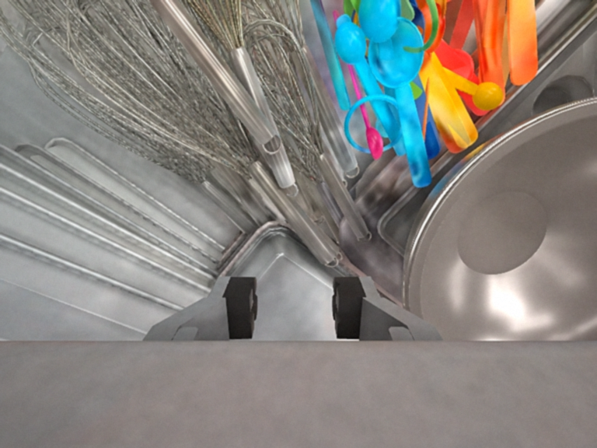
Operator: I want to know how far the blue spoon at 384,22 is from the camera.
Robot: 8 inches
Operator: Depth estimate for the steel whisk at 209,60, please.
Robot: 7 inches
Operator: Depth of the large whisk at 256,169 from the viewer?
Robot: 9 inches
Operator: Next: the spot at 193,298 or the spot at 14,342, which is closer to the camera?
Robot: The spot at 14,342
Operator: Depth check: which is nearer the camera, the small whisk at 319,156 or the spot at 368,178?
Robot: The small whisk at 319,156
